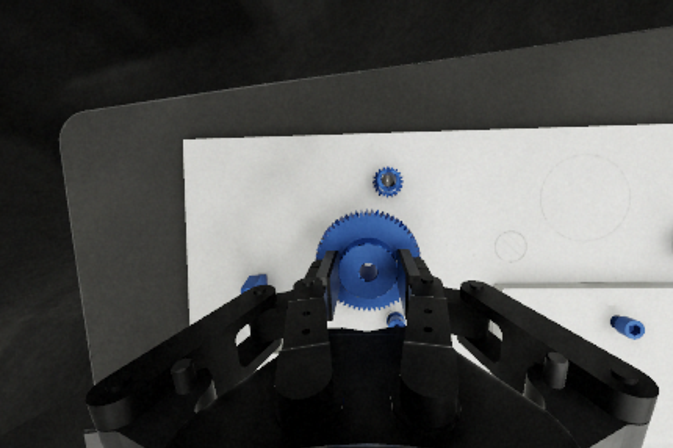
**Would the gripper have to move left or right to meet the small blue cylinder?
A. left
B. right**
B

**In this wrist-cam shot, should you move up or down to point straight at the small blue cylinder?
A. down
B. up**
A

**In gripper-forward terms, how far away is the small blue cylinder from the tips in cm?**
1.1 cm.

